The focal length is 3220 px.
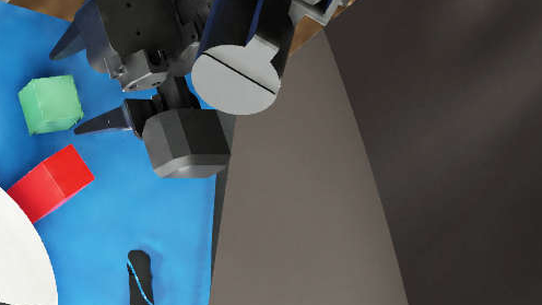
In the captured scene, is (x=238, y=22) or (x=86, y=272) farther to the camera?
(x=86, y=272)

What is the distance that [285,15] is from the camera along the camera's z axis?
2.057 metres

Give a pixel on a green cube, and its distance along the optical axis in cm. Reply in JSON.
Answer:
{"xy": [49, 114], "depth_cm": 221.8}

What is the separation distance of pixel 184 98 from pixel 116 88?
0.129 metres

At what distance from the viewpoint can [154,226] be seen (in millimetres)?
2253

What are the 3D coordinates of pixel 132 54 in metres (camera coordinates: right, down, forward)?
(-0.090, -0.064, 2.096)

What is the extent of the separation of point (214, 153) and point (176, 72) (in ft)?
0.198

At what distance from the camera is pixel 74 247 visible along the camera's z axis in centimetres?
221.9

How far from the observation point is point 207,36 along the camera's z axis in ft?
6.743

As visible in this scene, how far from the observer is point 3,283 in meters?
2.180

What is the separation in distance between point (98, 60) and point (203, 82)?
8.8 cm

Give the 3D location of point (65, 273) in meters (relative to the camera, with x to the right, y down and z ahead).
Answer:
(-0.141, 0.083, 2.208)

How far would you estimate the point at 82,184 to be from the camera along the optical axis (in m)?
2.172

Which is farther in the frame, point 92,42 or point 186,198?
point 186,198

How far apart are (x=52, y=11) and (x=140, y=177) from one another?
74.8cm

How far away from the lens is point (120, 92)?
228.1 cm

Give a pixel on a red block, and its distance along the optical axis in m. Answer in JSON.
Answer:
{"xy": [46, 191], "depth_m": 2.175}

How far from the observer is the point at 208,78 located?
205.4cm
